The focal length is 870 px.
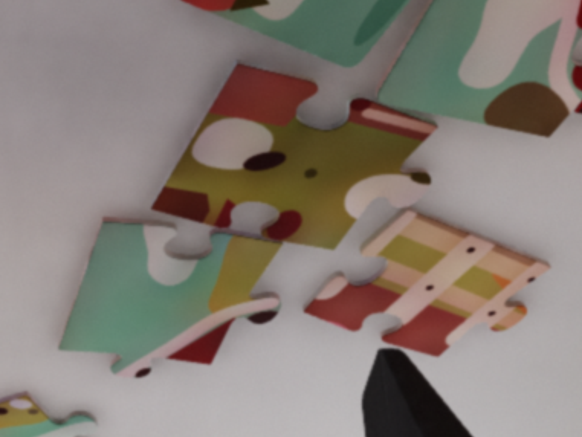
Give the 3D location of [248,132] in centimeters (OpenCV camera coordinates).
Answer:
(-1.0, -2.0, 19.9)

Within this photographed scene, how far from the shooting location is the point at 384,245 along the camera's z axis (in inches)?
9.31

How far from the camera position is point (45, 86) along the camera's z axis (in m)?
0.181

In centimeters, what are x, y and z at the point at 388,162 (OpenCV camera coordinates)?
(2.2, -1.4, 21.5)

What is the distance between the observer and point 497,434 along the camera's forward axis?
32.7 cm

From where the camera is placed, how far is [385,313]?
0.864 ft

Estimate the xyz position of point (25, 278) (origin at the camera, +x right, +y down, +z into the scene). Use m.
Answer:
(-0.071, 0.016, 0.223)

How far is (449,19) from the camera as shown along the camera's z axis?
0.188 m

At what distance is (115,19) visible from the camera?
17.3 cm

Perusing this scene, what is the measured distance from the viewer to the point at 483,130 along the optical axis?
217 millimetres

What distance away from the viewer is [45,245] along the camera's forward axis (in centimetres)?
21.6

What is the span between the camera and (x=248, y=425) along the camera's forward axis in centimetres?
29.5
